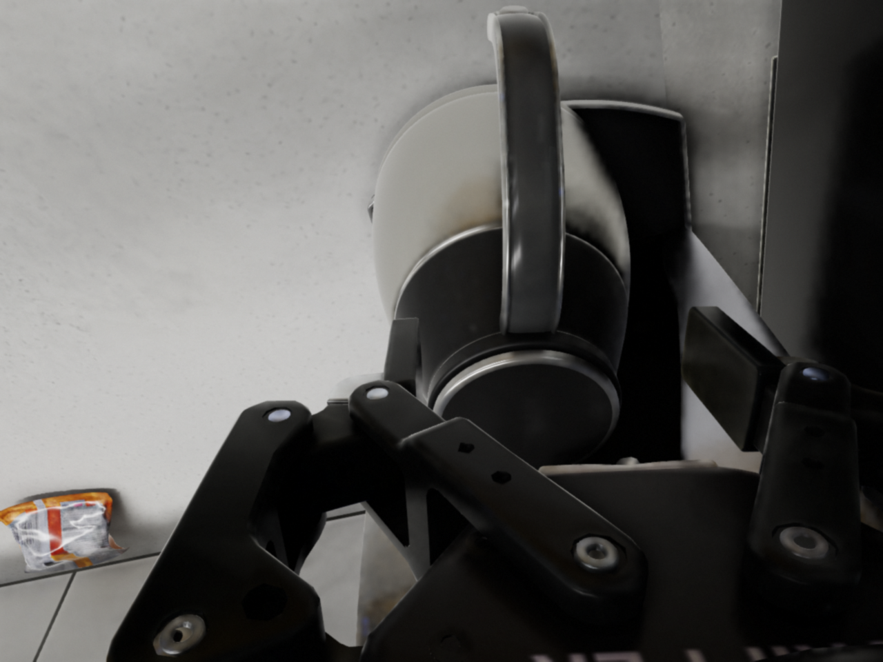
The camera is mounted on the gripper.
Is the surface at 857,368 within a radius of 10 centimeters around the gripper fingertips?
Answer: Nope.
Using the camera on the wrist, should the hand be nudged up or down to point right at the surface at 548,214? Reply in plain English.
Answer: Going by the hand-eye camera, the hand must shift toward the surface at 548,214 up.
Vertically, in the gripper's view, how far is the surface at 634,125 from the jaws' center line? Reply in plain English.
Answer: To bring the jaws onto the surface at 634,125 vertically in the wrist view, the gripper should travel 3.5 centimeters up.
Moving forward 10 centimeters along where it's aimed, does the hand stay short of the surface at 548,214?
Answer: Nope.
